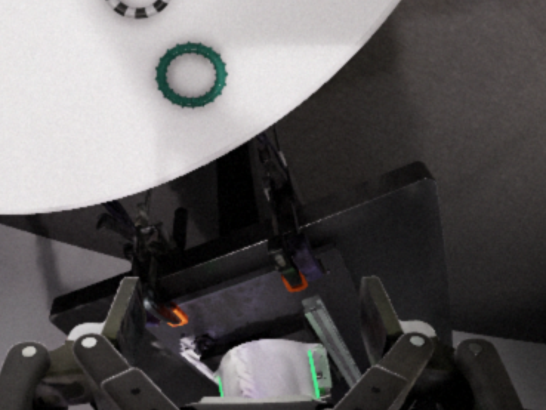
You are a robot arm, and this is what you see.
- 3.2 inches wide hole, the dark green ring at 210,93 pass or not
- Yes.
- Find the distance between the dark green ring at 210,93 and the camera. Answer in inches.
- About 15.0 inches.
